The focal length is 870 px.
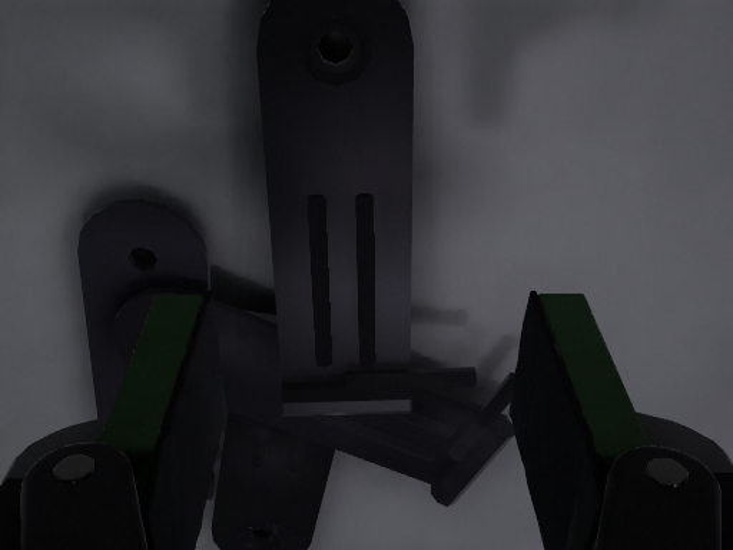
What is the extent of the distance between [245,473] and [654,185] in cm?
13.3

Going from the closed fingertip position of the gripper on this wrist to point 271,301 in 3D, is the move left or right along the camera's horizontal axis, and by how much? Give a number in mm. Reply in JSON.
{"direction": "left", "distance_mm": 24}

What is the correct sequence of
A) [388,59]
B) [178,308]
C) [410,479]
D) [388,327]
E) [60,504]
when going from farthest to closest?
1. [410,479]
2. [388,327]
3. [388,59]
4. [178,308]
5. [60,504]

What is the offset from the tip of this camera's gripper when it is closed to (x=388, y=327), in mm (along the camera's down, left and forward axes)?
(0, -5, 54)

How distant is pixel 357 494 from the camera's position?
0.251 meters

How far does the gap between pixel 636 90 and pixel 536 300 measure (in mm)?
65

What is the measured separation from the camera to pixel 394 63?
6.56 inches

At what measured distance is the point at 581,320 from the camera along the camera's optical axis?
0.127 m

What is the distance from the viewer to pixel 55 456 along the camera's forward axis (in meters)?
0.097

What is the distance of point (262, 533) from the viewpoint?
264 millimetres

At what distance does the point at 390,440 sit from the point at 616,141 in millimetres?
93

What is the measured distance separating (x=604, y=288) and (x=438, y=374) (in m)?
0.044

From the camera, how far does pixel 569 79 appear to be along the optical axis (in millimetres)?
173

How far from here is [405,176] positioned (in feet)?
0.584

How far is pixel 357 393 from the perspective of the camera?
0.654 feet

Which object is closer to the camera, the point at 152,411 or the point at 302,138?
the point at 152,411

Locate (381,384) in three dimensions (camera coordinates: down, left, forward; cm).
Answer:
(2.5, -0.3, 19.8)

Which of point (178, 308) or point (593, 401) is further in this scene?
point (178, 308)

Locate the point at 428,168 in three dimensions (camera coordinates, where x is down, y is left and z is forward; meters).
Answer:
(-0.023, -0.013, 0.186)

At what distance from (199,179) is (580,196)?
8.3 centimetres

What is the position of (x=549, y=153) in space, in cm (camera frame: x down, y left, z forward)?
(-2.5, -3.8, 18.3)

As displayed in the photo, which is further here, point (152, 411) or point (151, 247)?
point (151, 247)

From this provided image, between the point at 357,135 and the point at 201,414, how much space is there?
0.239 ft

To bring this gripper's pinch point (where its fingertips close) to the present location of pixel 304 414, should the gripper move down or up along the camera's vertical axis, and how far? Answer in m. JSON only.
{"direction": "down", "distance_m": 0.021}

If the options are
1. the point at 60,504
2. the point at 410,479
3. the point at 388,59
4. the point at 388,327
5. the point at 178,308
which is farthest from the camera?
the point at 410,479

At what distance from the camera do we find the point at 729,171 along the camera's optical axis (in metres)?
0.183

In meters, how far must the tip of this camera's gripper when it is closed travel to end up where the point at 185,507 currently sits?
0.043
